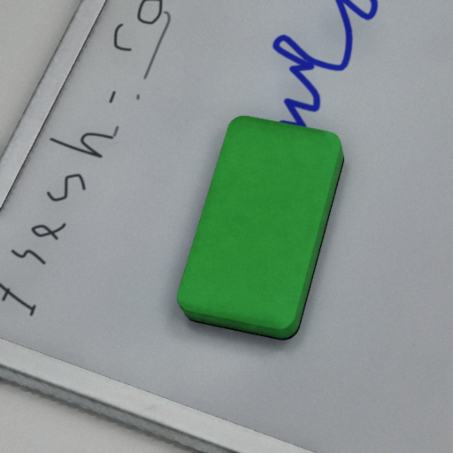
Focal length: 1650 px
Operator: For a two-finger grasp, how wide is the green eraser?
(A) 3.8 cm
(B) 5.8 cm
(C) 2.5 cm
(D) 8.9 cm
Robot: (B)
